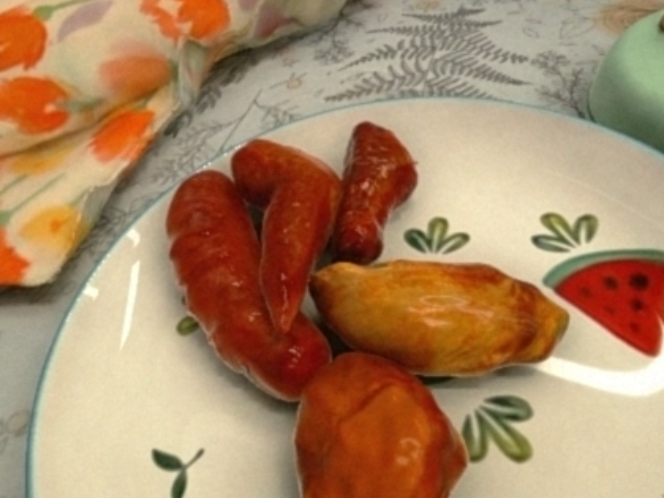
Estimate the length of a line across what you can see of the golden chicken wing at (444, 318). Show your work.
Actual size ≈ 6.6 cm
Opposite edges: (319, 313), (569, 324)
Size in pixels = √((569 − 319)² + (324 − 313)²) = 250 px
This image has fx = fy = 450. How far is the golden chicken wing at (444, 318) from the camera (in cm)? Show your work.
Distance from the camera = focal length × actual size ÷ size in pixels = 450 × 6.6 ÷ 250 = 11.9 cm
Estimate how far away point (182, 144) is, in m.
0.233
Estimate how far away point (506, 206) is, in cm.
16.4
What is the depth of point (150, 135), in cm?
22.3
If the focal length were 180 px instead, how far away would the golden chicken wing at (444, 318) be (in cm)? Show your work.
Distance from the camera = focal length × actual size ÷ size in pixels = 180 × 6.6 ÷ 250 = 4.8 cm
